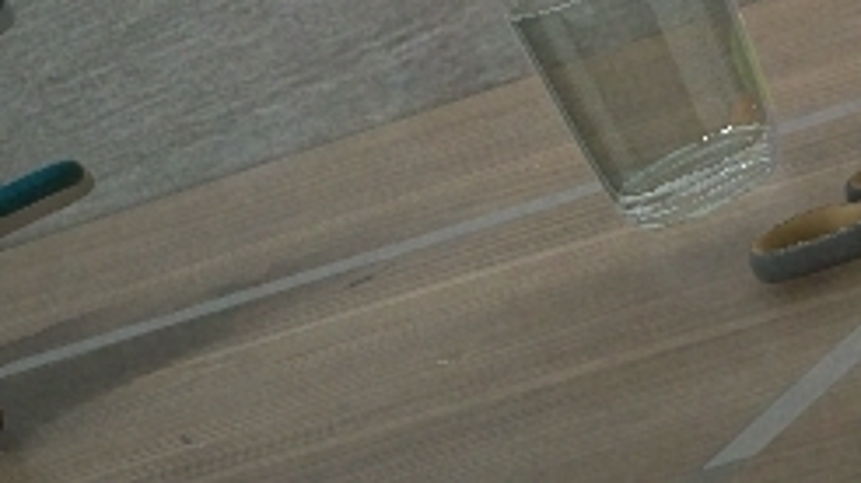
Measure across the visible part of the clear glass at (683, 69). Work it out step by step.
True span: about 7.1 cm
Edges: (567, 127), (748, 37)
Apparent span = sqrt((748 - 567)^2 + (127 - 37)^2) = 202 px
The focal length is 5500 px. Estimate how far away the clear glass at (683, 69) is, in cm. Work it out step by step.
Distance = focal length * true span / apparent span = 5500 * 7.1 / 202 = 193.3 cm
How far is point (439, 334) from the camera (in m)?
1.93
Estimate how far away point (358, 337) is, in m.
1.99
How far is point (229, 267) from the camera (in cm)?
225.8
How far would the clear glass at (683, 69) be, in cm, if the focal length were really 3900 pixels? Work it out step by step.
Distance = focal length * true span / apparent span = 3900 * 7.1 / 202 = 137.1 cm
